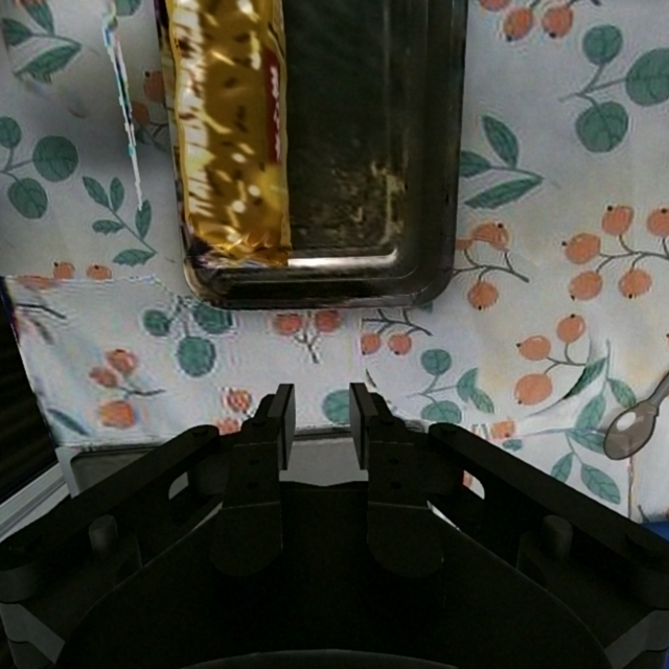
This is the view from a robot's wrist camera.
**Which way is the spoon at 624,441 from the fingertips, left or right, and how far? Give it in inches. Tell me briefly.**
Estimate: 9.2 inches to the right.

**Give the along-axis distance from the fingertip plane to the yellow biscuit package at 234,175. Give it in inches. Tell me briefly.**
2.2 inches more.

**Test item: indicate whether the yellow biscuit package is located left or right of the gripper. Tell me briefly.**
For the yellow biscuit package, it's left.

**Gripper-to-surface at 513,411 alignment offset, please. Give it in inches. Tell me briefly.**
5.9 inches to the right and 1.9 inches down, roughly.

**my fingertips and the surface at 90,117, less than 22 inches apart? Write 1 for yes and 0 for no.**
1

